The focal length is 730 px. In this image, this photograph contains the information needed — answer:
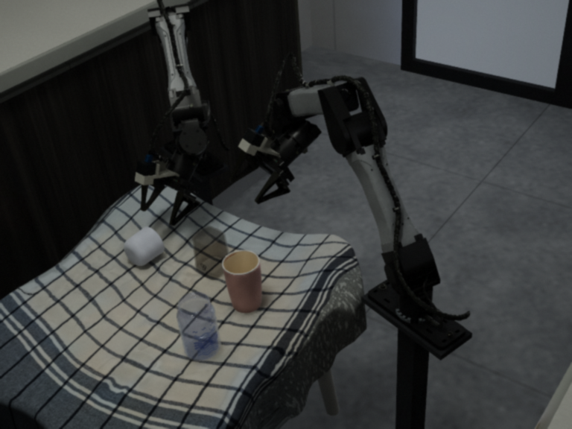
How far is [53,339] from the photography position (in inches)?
56.14

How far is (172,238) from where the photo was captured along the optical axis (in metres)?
1.657

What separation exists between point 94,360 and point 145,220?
16.79 inches

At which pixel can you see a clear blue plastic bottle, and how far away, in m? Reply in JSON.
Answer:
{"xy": [196, 333], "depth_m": 1.302}

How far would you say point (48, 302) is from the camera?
1516 millimetres

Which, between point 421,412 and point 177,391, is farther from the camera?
point 421,412

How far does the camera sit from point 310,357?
142.6 centimetres

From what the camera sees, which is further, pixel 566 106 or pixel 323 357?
pixel 566 106

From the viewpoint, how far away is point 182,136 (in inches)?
59.21

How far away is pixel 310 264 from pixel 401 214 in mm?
276

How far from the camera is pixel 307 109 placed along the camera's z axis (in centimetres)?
146.6

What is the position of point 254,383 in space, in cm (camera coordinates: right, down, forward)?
(-5.7, 30.5, 131.1)

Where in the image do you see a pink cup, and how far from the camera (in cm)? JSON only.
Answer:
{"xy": [243, 299], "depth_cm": 141.6}

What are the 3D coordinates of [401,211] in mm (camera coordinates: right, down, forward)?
(209, -5, 1324)

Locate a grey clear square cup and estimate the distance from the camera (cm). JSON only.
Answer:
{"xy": [208, 258], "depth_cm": 150.3}

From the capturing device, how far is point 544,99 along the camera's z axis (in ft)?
9.892

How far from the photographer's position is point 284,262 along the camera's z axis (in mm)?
1559

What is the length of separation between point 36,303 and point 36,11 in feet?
2.806

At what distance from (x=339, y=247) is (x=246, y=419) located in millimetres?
424

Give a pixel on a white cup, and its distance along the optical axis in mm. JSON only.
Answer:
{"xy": [144, 252], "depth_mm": 1554}

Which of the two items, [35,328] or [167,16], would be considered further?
[167,16]
